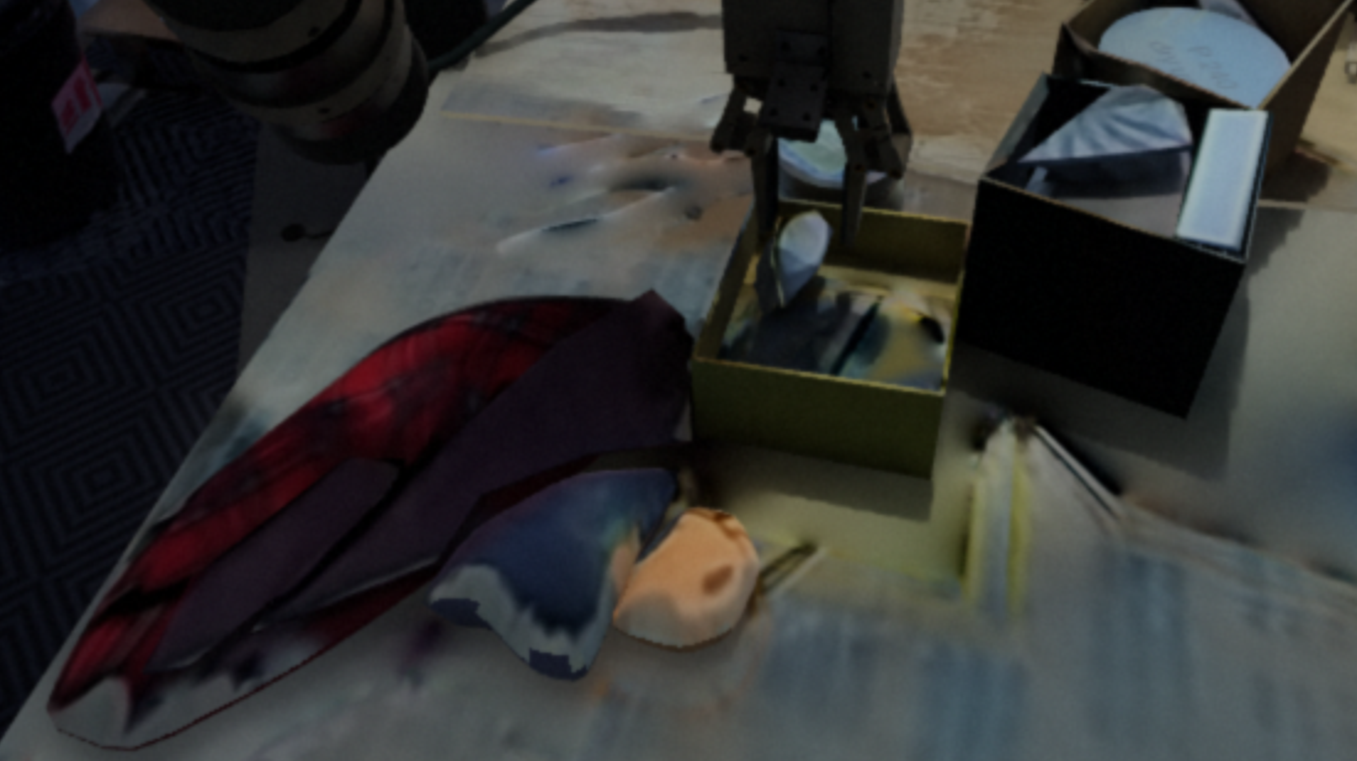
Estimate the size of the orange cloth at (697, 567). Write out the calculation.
Physical size ≈ 7.6 cm
Opposite edges: (661, 649), (722, 512)
Apparent size = √((722 − 661)² + (649 − 512)²) = 150 px
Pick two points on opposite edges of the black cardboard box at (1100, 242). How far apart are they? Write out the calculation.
Physical size ≈ 13.5 cm
Opposite edges: (973, 219), (1243, 268)
Apparent size = √((1243 − 973)² + (268 − 219)²) = 274 px
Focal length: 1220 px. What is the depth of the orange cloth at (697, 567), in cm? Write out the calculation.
Depth = focal length × physical size ÷ apparent size = 1220 × 7.6 ÷ 150 = 61.8 cm
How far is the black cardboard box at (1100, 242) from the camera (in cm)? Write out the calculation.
Depth = focal length × physical size ÷ apparent size = 1220 × 13.5 ÷ 274 = 60.1 cm
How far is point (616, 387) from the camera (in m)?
0.665
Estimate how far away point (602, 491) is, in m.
0.608
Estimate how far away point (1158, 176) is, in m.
0.669
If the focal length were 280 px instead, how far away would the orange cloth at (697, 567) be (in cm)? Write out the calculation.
Depth = focal length × physical size ÷ apparent size = 280 × 7.6 ÷ 150 = 14.2 cm
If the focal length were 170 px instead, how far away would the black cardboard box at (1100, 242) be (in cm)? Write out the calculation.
Depth = focal length × physical size ÷ apparent size = 170 × 13.5 ÷ 274 = 8.4 cm
